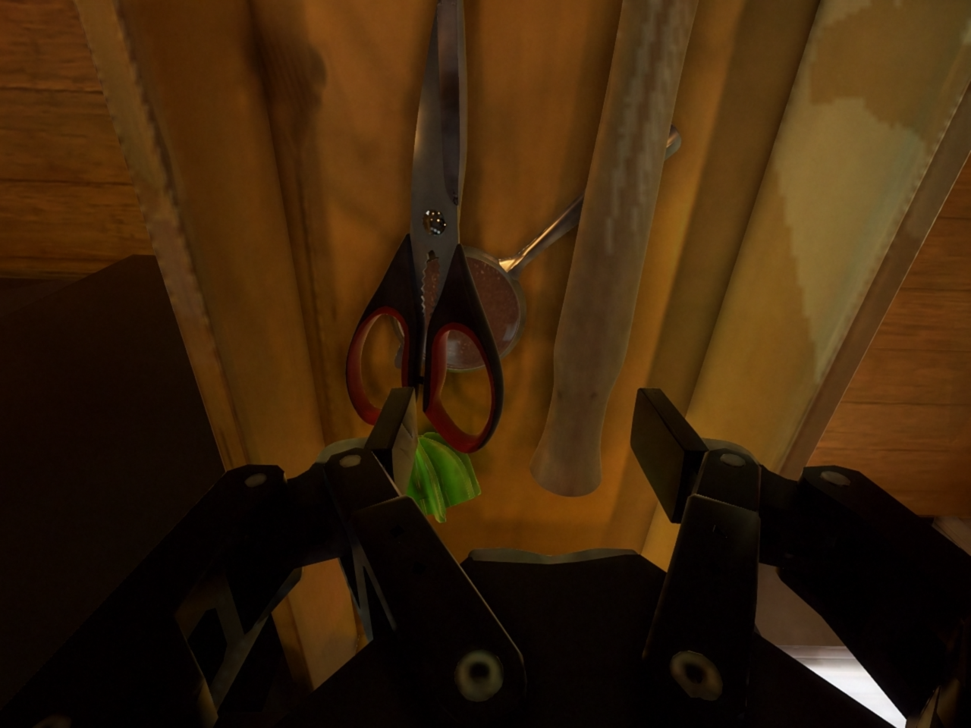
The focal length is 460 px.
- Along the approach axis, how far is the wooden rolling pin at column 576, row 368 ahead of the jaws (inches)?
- About 3.4 in.
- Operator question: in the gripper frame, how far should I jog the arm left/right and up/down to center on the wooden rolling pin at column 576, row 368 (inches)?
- Right by 1.4 in / down by 0.9 in.
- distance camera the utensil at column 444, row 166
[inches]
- About 8.0 in.
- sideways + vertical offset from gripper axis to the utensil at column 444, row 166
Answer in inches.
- Left by 1.2 in / up by 2.9 in.
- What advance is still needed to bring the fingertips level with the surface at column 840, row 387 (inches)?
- About 1.4 in.
